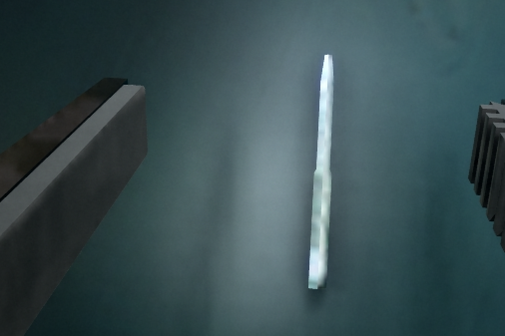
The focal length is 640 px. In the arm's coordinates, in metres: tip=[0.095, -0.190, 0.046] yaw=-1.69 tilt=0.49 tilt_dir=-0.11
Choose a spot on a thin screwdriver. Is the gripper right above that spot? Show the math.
Thin screwdriver: pixel (322, 248)
Spot straight below the gripper: (310, 171)
Error right in the picture ≈ 0.005 m
Error up in the picture ≈ -0.022 m
Picture right, in the arm's axes = (cos(yaw), sin(yaw)) = (cos(-1.69), sin(-1.69)) = (-0.119, -0.993)
Picture up, in the arm's axes = (-sin(yaw), cos(yaw)) = (0.993, -0.119)
Move = error right × picture right + error up × picture up = 0.005 × (-0.119, -0.993) + (-0.022) × (0.993, -0.119) = (-0.022, -0.002) m
Goal = tip + move = (0.095, -0.190) + (-0.022, -0.002) = (0.073, -0.192) m
Length of the move = √((-0.022)² + (-0.002)²) = 0.022 m
Lined up (within 0.02 m)? 0.022 ≥ 0.02, so no
